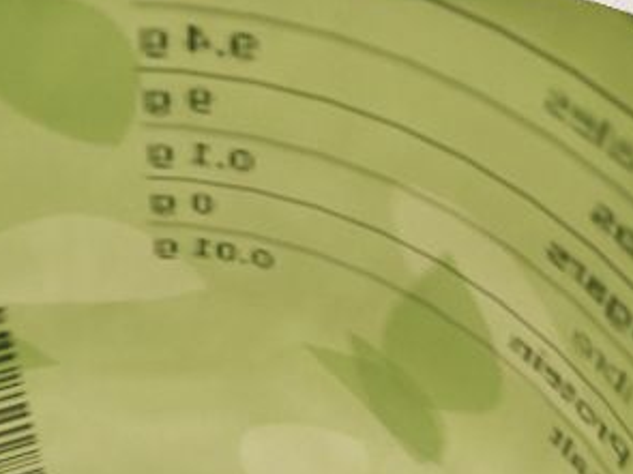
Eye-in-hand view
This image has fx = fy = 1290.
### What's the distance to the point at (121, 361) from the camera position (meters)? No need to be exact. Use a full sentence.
Seen from the camera, the point at (121, 361) lies at a depth of 0.10 meters.

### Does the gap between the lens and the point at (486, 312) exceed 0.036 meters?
Yes.

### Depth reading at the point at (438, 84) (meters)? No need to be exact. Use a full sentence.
The point at (438, 84) has a depth from the camera of 0.07 meters.

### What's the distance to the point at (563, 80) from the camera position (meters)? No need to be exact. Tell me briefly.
The depth at the point at (563, 80) is 0.06 meters.

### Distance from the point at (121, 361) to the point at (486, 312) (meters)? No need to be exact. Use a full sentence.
The 3D distance between the point at (486, 312) and the point at (121, 361) comes to 0.03 meters.

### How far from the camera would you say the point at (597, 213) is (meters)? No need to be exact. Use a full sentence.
From where the picture was taken, the point at (597, 213) is about 0.07 meters away.

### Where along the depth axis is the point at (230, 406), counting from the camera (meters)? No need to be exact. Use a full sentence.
The camera sees the point at (230, 406) at a depth of 0.11 meters.

